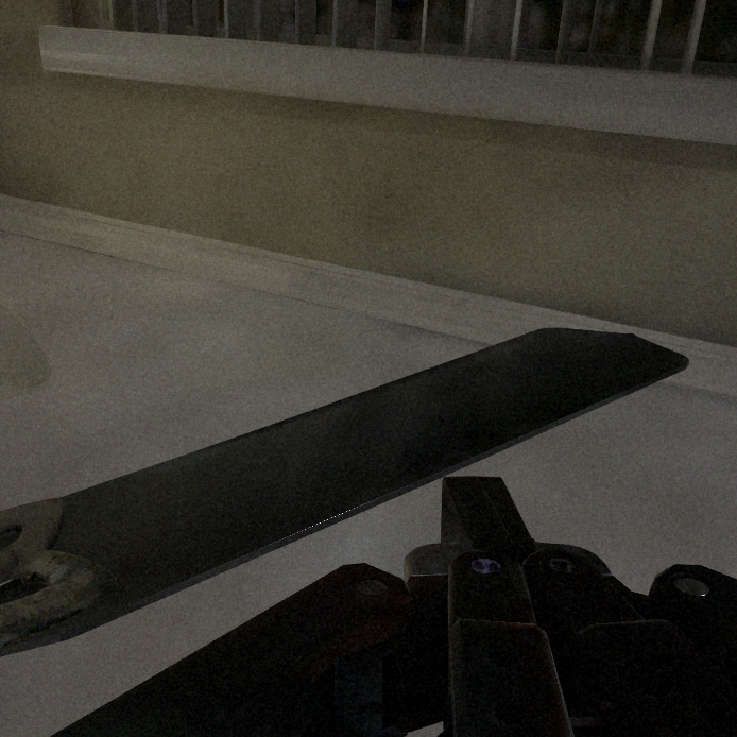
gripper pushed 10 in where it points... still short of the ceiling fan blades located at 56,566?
No

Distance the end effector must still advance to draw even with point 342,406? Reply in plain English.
Along where the gripper points, the separation between its tips and point 342,406 is 36.3 cm.

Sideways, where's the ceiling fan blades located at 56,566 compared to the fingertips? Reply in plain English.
I need to move sideways to line up with the ceiling fan blades located at 56,566, and the move is 16.6 cm left.

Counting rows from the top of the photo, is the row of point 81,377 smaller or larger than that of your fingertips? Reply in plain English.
The row number is smaller for point 81,377.

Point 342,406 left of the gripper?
Yes

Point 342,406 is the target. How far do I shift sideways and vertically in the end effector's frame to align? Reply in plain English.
In gripper coordinates, pointing the fingers straight at point 342,406 calls for a shift of 3.0 cm left and 8.5 cm down.

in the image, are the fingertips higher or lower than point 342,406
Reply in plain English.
In the image, the fingertips appear lower than point 342,406.

